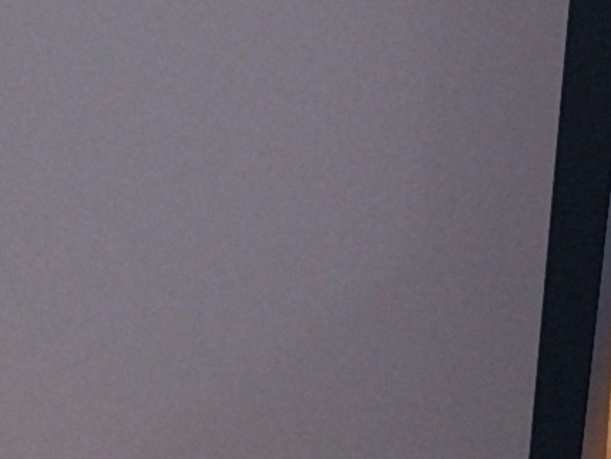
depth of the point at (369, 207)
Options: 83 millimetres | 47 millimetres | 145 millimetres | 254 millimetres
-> 254 millimetres
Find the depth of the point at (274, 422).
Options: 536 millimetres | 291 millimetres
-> 291 millimetres
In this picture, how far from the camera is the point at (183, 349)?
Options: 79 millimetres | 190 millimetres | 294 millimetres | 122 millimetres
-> 294 millimetres
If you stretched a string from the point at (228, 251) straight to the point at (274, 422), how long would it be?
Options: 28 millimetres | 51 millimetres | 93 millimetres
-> 51 millimetres
